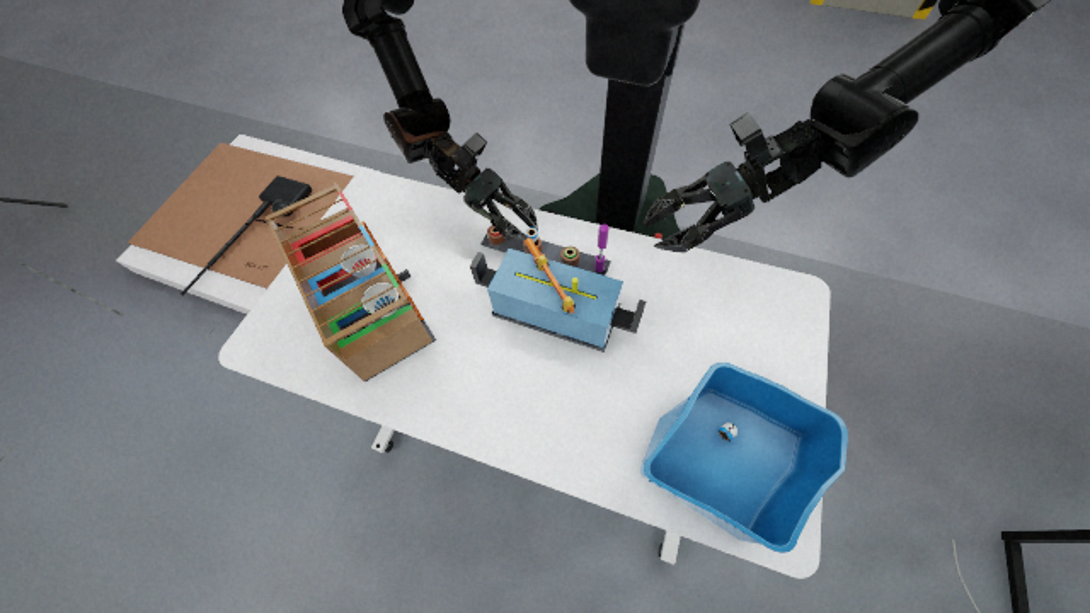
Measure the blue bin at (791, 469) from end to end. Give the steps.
True size ≈ 25.8 cm
Edge pixels: (704, 517), (787, 388)
Size in the image = √((787 - 704)² + (517 - 388)²) = 153 px
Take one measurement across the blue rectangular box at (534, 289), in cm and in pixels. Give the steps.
True size ≈ 35.0 cm
Edge pixels: (470, 269), (640, 322)
Size in the image = √((640 - 470)² + (322 - 269)²) = 178 px
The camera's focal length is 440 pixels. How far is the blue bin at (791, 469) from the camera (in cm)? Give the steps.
Depth = focal length · true size / size in the image = 440 · 25.8 / 153 = 74.2 cm
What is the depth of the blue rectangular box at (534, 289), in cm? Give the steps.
Depth = focal length · true size / size in the image = 440 · 35.0 / 178 = 86.5 cm
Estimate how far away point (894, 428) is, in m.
1.560
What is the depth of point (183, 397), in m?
1.721
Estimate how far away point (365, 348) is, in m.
0.801
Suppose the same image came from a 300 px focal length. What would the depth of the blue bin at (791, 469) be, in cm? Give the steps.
Depth = focal length · true size / size in the image = 300 · 25.8 / 153 = 50.6 cm
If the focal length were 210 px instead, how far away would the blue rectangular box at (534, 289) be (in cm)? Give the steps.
Depth = focal length · true size / size in the image = 210 · 35.0 / 178 = 41.3 cm
